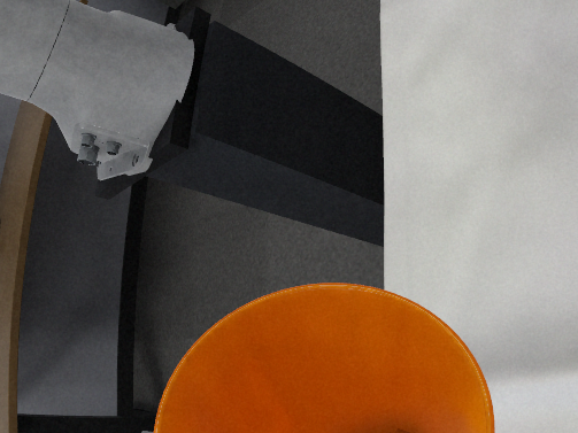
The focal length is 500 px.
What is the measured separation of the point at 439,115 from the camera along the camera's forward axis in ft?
1.056

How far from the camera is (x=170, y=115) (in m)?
0.488

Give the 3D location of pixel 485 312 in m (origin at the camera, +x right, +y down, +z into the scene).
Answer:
(0.111, 0.055, 0.265)

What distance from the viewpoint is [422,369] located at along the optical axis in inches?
4.24

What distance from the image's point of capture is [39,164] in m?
1.387

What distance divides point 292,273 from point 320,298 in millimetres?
1391

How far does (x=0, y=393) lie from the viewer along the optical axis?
50.10 inches

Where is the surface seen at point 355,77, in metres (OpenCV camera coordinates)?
(0.193, -0.428, 1.490)

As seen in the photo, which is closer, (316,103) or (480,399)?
(480,399)

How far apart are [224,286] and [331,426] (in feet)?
5.354

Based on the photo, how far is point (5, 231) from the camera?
1567 mm

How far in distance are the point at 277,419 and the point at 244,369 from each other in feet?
0.086

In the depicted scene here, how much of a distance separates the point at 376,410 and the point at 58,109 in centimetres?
45.2

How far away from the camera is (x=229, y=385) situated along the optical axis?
0.369 feet

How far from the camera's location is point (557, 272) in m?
0.237

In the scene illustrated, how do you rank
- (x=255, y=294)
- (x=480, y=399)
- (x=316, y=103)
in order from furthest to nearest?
(x=255, y=294) → (x=316, y=103) → (x=480, y=399)
